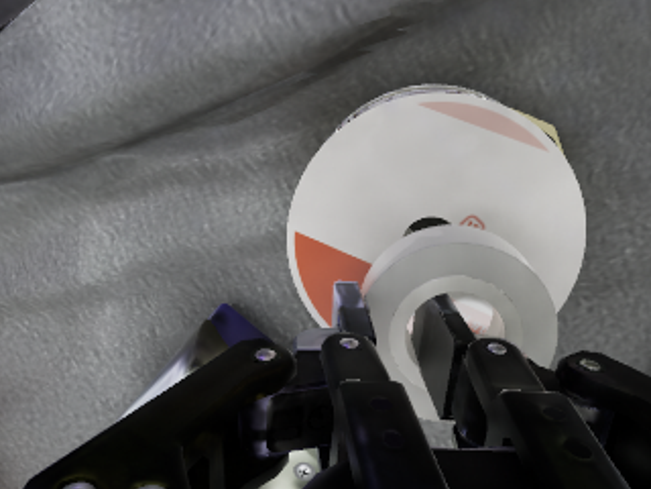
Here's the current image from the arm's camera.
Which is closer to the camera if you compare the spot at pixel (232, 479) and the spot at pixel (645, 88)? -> The spot at pixel (232, 479), it seems.
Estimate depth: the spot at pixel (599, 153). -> Around 9.0 inches.
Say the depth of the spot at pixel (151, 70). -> Approximately 8.4 inches.
